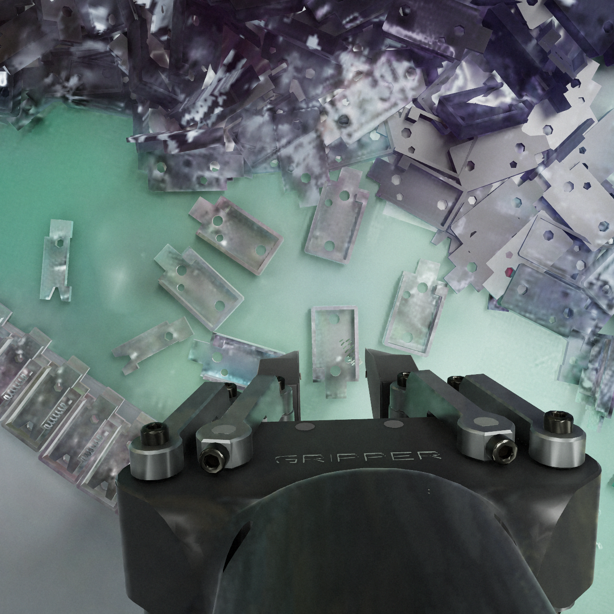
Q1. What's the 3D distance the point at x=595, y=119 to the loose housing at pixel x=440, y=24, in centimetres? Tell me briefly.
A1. About 7.4 cm.

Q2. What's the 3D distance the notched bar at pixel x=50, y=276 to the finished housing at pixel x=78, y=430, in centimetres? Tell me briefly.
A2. About 6.2 cm.

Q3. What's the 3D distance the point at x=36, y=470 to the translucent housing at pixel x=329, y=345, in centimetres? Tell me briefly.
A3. About 13.0 cm.

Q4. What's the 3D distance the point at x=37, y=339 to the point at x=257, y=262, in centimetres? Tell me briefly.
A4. About 9.3 cm.

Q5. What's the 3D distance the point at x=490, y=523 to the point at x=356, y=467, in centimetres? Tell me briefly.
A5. About 3.6 cm.

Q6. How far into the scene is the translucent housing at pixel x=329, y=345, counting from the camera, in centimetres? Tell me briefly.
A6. I'd estimate 25.3 cm.

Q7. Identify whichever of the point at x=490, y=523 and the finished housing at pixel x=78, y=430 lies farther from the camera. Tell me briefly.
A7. The finished housing at pixel x=78, y=430 sits farther back.

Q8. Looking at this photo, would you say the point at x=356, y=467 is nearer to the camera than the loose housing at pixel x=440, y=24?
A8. Yes

